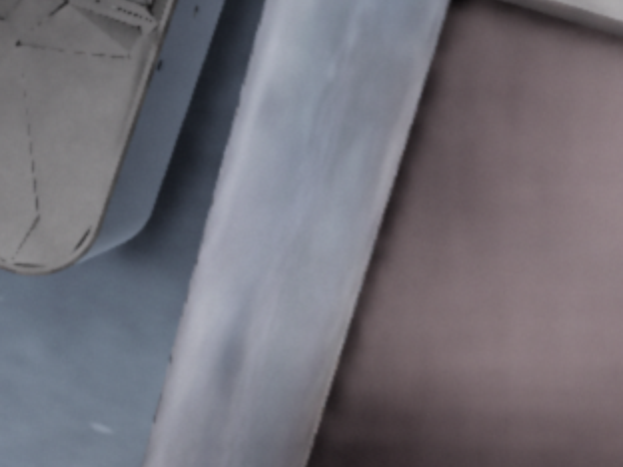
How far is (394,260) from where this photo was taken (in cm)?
17.8

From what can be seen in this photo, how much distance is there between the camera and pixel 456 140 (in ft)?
0.58

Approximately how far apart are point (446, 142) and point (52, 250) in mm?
541

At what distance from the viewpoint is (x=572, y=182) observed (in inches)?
6.92

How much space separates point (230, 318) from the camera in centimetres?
16.9

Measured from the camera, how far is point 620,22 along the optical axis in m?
0.16

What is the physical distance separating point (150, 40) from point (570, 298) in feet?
1.74

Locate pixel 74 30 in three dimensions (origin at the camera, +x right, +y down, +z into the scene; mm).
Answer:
(-153, -130, 665)

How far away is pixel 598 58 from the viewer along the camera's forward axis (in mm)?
174

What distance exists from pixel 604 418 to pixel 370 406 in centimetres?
4.2

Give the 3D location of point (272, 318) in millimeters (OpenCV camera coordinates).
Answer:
(-7, 14, 169)

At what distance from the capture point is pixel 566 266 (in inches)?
6.97

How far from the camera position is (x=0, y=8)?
0.67 meters

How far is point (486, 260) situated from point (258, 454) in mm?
52

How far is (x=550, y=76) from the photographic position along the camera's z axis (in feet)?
0.57

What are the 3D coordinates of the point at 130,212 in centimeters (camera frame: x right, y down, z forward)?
(-13.6, -1.5, 76.4)
